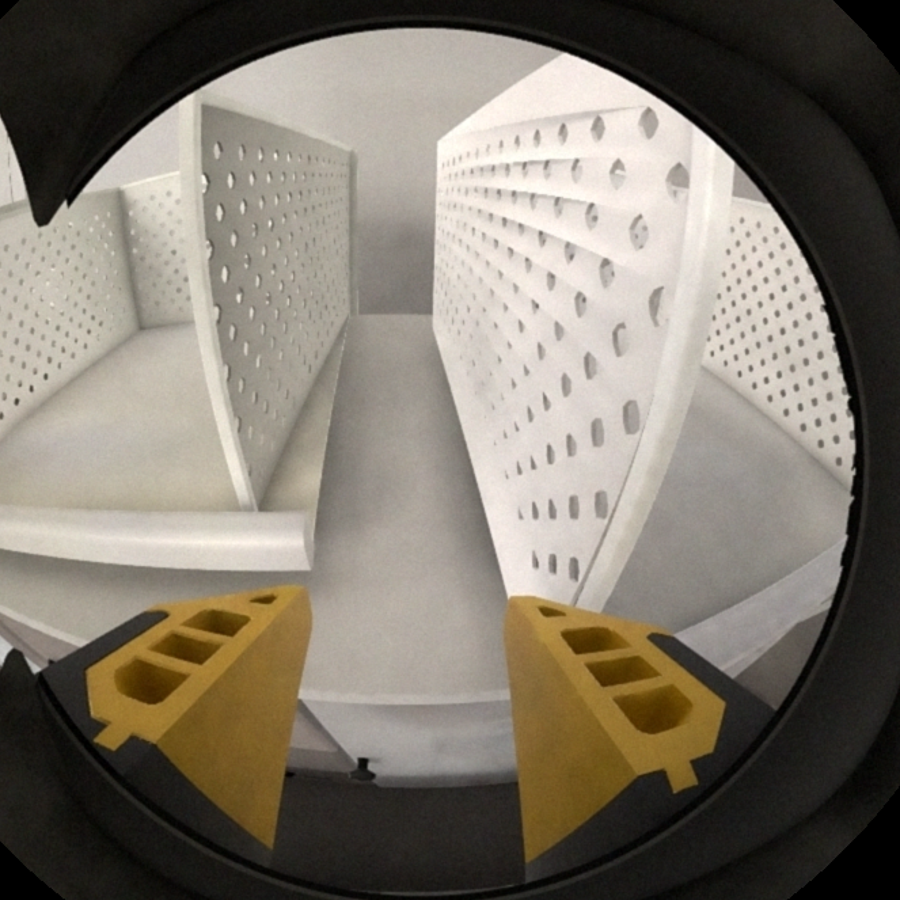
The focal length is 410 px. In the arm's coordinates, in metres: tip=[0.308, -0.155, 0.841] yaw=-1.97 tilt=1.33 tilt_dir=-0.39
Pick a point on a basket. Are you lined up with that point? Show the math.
Basket: pixel (102, 436)
Where the gripper would land if lowered vertically: (413, 801)
Error right in the picture ≈ -0.248 m
Error up in the picture ≈ 0.148 m
Picture right, in the arm's axes = (cos(yaw), sin(yaw)) = (cos(-1.97), sin(-1.97)) = (-0.389, -0.921)
Picture up, in the arm's axes = (-sin(yaw), cos(yaw)) = (0.921, -0.389)
Move = error right * picture right + error up * picture up = -0.248 * (-0.389, -0.921) + 0.148 * (0.921, -0.389) = (0.233, 0.171) m
Goal = tip + move = (0.308, -0.155) + (0.233, 0.171) = (0.541, 0.016) m
Length of the move = sqrt(0.233^2 + 0.171^2) = 0.289 m
Lined up (within 0.02 m)? 0.289 >= 0.02, so no
